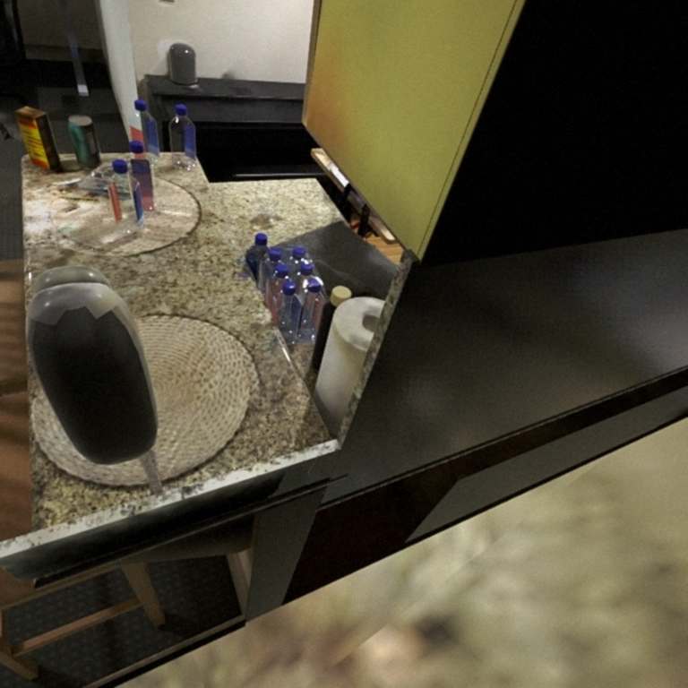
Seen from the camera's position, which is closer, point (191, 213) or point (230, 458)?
point (230, 458)

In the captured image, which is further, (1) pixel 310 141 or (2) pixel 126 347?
(1) pixel 310 141

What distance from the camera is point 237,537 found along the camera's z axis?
0.868 m

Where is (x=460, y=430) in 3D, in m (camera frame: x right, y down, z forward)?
(0.239, 0.177, 0.905)

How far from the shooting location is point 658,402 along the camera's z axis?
170.1 centimetres

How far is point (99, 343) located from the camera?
0.329 metres

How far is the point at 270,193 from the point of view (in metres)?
1.595

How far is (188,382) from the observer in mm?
858

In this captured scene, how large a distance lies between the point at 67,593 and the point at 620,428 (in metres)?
2.062

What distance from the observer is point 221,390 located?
860mm

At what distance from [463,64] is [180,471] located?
2.249ft

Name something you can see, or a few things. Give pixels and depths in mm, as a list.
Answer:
- clear water bottle (121, 203): 1039 mm

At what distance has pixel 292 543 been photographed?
988mm

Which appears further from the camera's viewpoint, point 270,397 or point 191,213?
point 191,213

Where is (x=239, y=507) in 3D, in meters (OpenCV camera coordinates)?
(-0.169, 0.264, 0.715)

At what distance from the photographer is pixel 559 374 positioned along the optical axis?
2.972 feet

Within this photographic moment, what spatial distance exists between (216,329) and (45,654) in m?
1.156

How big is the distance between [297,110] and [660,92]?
2289 mm
